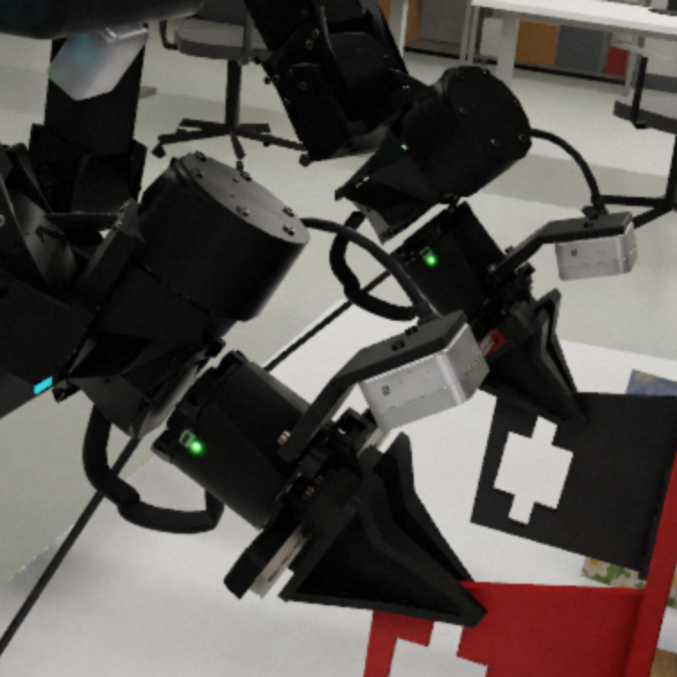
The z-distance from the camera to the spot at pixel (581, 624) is 0.56 meters.
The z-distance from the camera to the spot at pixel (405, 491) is 0.59 meters.
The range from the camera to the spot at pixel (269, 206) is 0.57 meters.
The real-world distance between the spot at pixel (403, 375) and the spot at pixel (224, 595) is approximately 0.45 meters.
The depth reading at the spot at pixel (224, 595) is 0.94 meters.
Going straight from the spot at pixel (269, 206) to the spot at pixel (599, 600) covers 0.21 meters.
